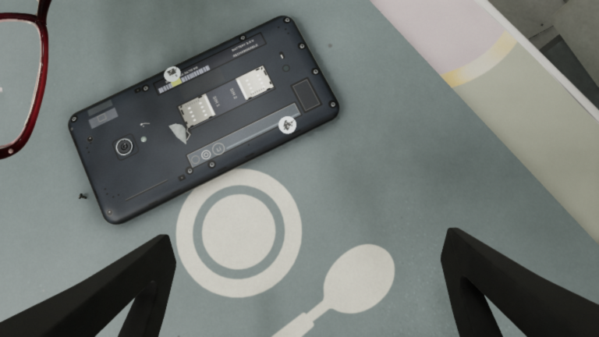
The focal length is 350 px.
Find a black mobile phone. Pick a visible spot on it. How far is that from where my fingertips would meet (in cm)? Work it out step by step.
Where the fingertips would meet: pixel (305, 245), depth ≈ 11.6 cm
Black mobile phone: pixel (220, 135), depth ≈ 20.7 cm
Ahead = object depth − fingertip depth = 20.7 − 11.6 = 9.1 cm
Right of the fingertips ≈ -4.8 cm
Down from the fingertips ≈ -4.5 cm
Distance = √(ahead² + right² + down²) = √(9.1² + (-4.8)² + (-4.5)²) = 11.2 cm
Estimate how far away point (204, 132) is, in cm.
20.7
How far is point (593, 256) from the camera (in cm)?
19.7
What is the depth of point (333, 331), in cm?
19.5
